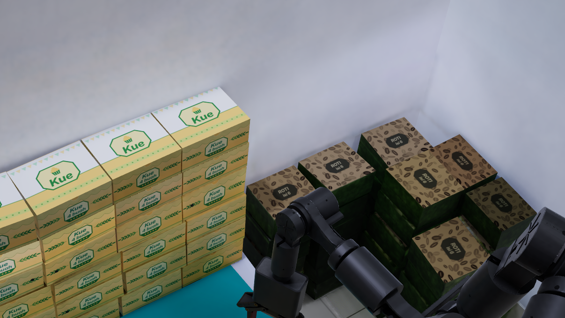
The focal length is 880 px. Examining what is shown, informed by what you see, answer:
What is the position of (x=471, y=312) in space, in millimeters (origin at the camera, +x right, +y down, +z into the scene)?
(284, 230, 1318)

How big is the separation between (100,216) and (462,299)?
67.2cm

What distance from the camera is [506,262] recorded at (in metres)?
1.204

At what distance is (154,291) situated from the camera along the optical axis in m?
1.842

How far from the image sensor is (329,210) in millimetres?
1542

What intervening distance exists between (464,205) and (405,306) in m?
0.711

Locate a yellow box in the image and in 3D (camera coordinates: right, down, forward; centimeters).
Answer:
[213, 132], at (-13.1, -5.0, 167.0)

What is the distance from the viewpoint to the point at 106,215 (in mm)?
1610

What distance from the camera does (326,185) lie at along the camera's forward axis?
2041 mm

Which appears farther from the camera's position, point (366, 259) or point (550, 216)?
point (366, 259)

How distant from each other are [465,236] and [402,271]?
7.41 inches

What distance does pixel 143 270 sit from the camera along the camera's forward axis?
1.776 meters

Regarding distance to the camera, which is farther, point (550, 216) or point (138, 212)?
point (138, 212)

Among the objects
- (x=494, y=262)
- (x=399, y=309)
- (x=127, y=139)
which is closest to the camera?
(x=494, y=262)

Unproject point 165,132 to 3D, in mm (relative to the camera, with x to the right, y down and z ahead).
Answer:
(-222, -50, 1657)

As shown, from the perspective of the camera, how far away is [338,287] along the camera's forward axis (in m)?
2.365

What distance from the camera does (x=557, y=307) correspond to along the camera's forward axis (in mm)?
1072

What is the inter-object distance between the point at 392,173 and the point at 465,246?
9.49 inches
